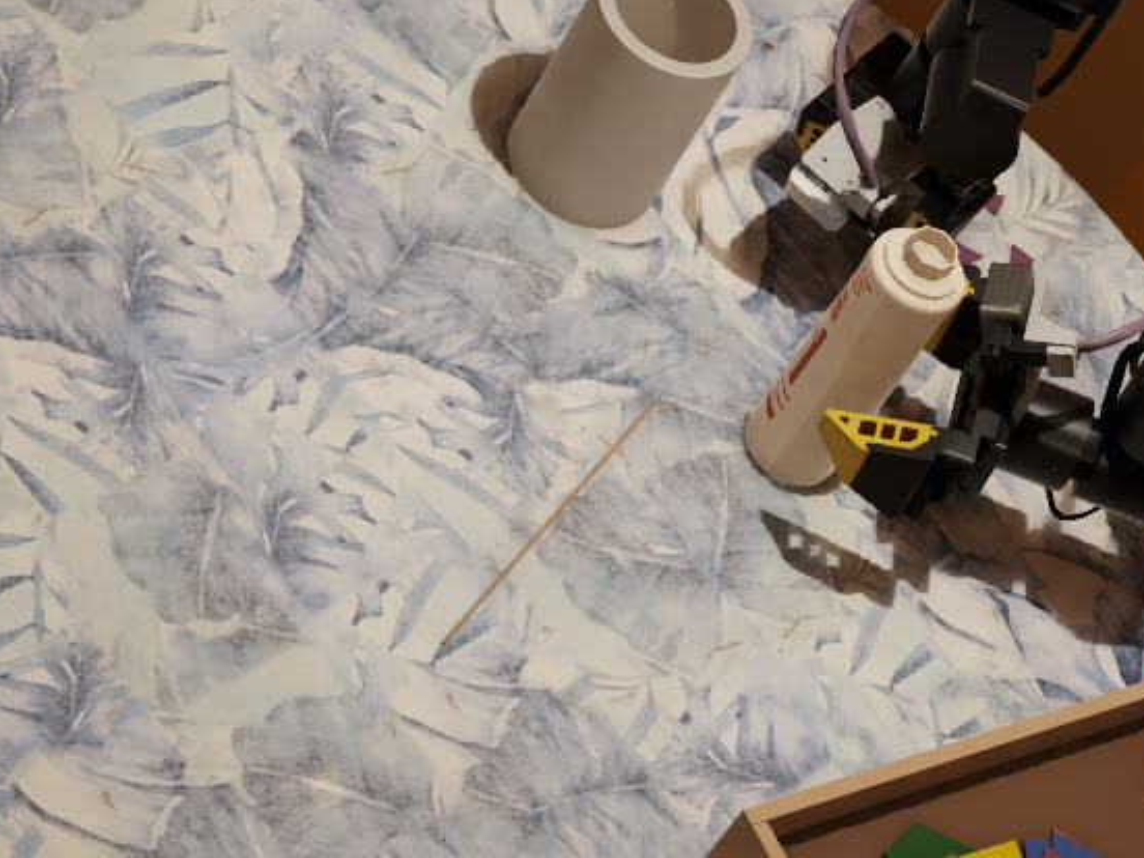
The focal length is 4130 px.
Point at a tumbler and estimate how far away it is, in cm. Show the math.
Location: (647, 25)
Opposite edges: (559, 45), (698, 128)
Size in pixels = √((698 - 559)² + (128 - 45)²) = 162 px
Actual size ≈ 9.4 cm
Distance from the camera = focal length × actual size / size in pixels = 4130 × 9.4 / 162 = 239.6 cm
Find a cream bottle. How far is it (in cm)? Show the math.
Location: (817, 380)
Opposite edges: (816, 324), (899, 383)
Size in pixels = √((899 - 816)² + (383 - 324)²) = 102 px
Actual size ≈ 5.7 cm
Distance from the camera = focal length × actual size / size in pixels = 4130 × 5.7 / 102 = 230.8 cm
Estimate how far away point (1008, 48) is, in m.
2.327
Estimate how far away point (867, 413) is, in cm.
234.0
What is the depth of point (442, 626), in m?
2.236
